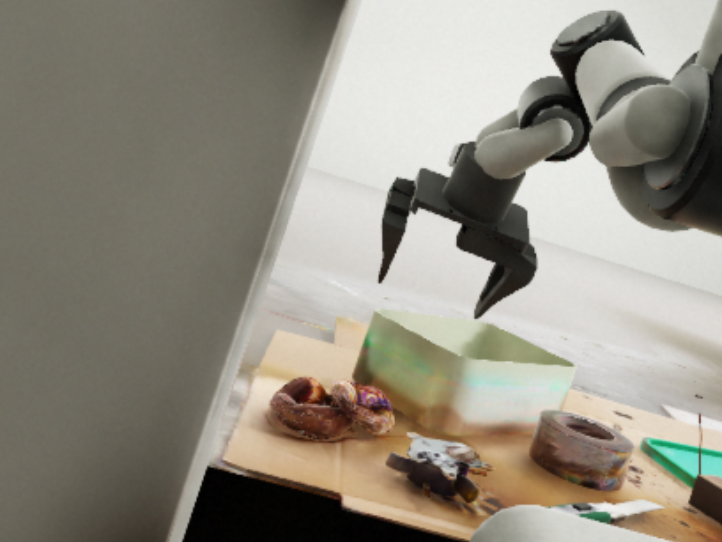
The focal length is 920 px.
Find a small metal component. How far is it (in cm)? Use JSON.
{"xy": [439, 461], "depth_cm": 63.7}
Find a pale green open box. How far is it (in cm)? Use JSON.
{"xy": [432, 383], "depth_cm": 77.6}
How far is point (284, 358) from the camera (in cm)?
84.9
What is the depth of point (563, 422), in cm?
81.3
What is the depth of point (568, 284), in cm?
240.4
